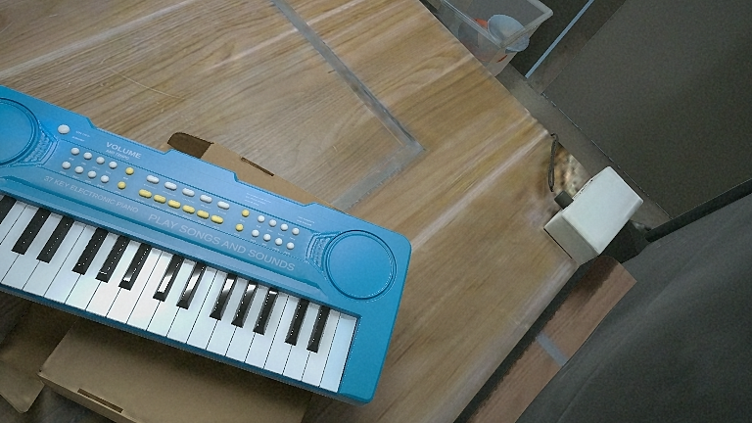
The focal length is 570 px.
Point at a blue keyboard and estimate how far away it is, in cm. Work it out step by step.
Pixel: (280, 297)
Edges: (154, 340), (212, 163)
Size in the image = √((212 − 154)² + (340 − 163)²) = 186 px
Real size ≈ 16.3 cm
Distance = focal length × real size / size in the image = 570 × 16.3 / 186 = 50.0 cm
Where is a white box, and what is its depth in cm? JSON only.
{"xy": [590, 220], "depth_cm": 76.4}
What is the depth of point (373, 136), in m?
0.768
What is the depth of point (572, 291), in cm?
83.0
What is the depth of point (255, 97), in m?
0.733
